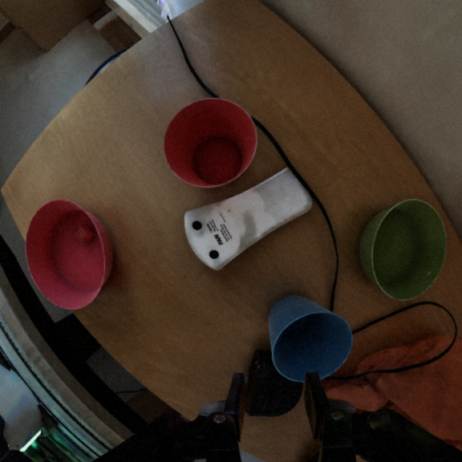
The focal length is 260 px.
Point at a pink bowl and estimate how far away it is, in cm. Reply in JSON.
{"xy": [55, 228], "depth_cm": 24.2}
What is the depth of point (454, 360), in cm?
22.4
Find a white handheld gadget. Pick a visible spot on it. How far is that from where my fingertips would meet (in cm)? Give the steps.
Where the fingertips would meet: pixel (275, 385), depth ≈ 12.3 cm
White handheld gadget: pixel (215, 228), depth ≈ 23.6 cm
Forward = object depth - fingertip depth = 23.6 - 12.3 = 11.3 cm
Right of the fingertips ≈ -5.4 cm
Down from the fingertips ≈ -8.4 cm
Total distance = √(forward² + right² + down²) = √(11.3² + (-5.4)² + (-8.4)²) = 15.1 cm
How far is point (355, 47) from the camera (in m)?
0.27
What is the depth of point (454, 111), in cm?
22.4
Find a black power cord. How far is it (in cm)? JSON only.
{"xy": [420, 365], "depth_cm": 19.5}
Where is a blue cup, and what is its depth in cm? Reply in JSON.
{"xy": [321, 347], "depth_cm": 24.3}
